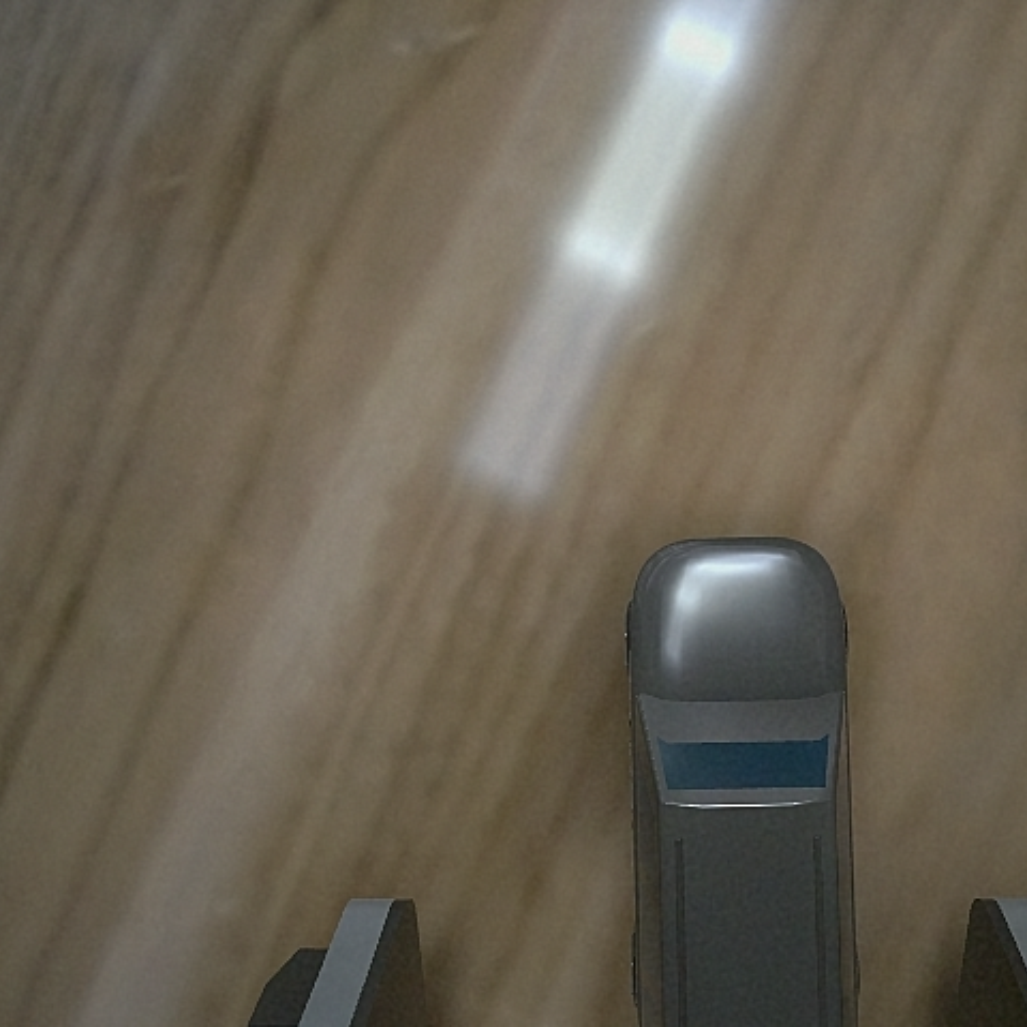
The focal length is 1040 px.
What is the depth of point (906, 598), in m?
0.149
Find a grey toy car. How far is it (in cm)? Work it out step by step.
Pixel: (782, 749)
Endpoints: (631, 784), (851, 780)
Span in pixels = sqrt((851 - 631)^2 + (784 - 780)^2) = 220 px
True span ≈ 2.8 cm
Distance = focal length * true span / span in pixels = 1040 * 2.8 / 220 = 13.2 cm
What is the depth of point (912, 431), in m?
0.151
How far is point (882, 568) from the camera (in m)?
0.150
